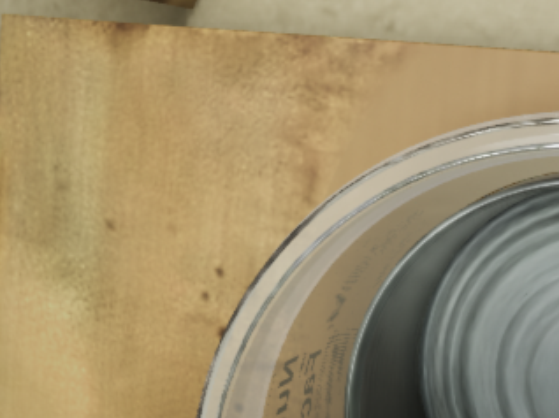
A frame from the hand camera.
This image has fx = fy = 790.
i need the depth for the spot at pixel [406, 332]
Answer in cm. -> 16.0
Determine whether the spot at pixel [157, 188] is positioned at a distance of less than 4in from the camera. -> no
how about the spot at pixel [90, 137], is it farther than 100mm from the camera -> yes
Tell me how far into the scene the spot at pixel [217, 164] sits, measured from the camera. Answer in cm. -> 19.7
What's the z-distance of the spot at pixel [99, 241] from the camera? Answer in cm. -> 21.6
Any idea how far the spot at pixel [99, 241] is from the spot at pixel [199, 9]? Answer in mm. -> 69
